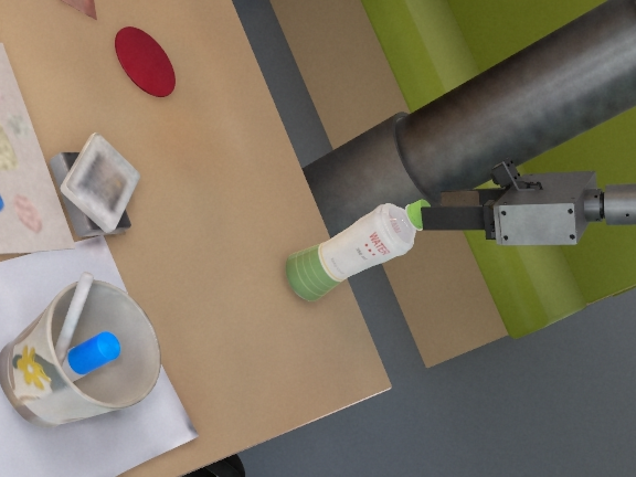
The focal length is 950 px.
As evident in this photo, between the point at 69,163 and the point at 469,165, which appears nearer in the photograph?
the point at 69,163

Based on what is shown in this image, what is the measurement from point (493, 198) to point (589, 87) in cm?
21.3

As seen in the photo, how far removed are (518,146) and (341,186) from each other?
256 mm

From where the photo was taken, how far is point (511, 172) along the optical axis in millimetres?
1036

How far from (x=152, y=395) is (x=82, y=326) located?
0.12 metres

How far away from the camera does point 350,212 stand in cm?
135.5

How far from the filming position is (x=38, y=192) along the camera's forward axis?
895 millimetres

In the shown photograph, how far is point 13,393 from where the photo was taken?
762 mm

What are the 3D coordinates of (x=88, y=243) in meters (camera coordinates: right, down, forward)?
(-0.222, 0.005, 0.924)

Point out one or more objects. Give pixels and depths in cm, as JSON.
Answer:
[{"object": "water bottle", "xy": [363, 247], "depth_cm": 111.5}, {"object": "red round coaster", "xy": [134, 50], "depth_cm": 111.6}, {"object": "whitish-grey pen", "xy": [78, 293], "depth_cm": 75.1}, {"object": "whitish-grey rounded rectangular slab", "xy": [107, 199], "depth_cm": 93.1}]

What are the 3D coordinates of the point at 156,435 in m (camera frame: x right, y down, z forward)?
(-0.149, 0.182, 0.880)

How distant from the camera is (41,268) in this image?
2.827ft

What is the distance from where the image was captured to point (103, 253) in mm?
934

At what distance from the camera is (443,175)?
1297mm

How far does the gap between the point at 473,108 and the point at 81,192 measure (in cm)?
56.9

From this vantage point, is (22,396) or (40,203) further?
(40,203)

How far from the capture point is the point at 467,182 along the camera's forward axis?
1308mm

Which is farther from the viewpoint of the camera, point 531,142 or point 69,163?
point 531,142
